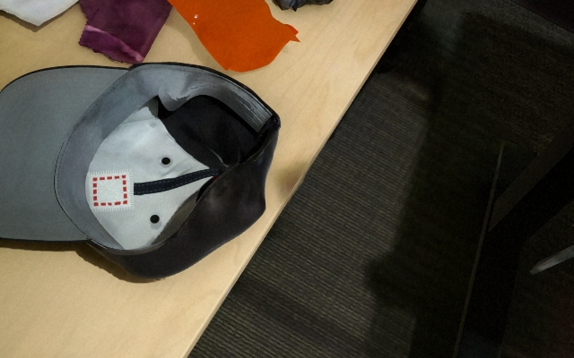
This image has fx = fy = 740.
| farther one between the spot at pixel (x=491, y=123) and the spot at pixel (x=84, y=115) | The spot at pixel (x=491, y=123). |
| camera-to-spot at pixel (x=390, y=195) distance | 1.58 meters. |
| distance the spot at pixel (x=573, y=16) to the spot at pixel (x=475, y=347) | 0.96 meters. |
| the spot at pixel (x=573, y=16) distance to camera | 1.86 meters. |
| farther from camera (the spot at pixel (x=56, y=308) vs the spot at pixel (x=475, y=347)) | The spot at pixel (x=475, y=347). |
| depth reading for the spot at pixel (x=43, y=104) | 0.65 meters. |
